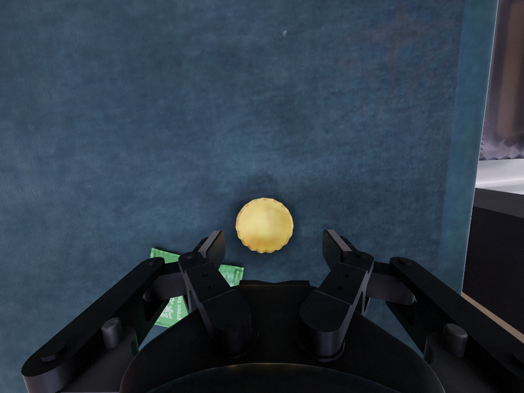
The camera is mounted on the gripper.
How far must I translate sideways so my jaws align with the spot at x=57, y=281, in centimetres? Left 22cm
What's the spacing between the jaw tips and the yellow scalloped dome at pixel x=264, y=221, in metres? 0.03m
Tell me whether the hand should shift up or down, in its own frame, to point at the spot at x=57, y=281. Down
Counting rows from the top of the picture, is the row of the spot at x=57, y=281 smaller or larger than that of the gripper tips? Larger
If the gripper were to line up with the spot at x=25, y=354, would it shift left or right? Left
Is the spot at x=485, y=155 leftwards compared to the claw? No
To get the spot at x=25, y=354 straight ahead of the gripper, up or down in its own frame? Down
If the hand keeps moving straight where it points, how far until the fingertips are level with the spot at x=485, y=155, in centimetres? 19cm
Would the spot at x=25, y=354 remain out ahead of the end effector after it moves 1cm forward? Yes
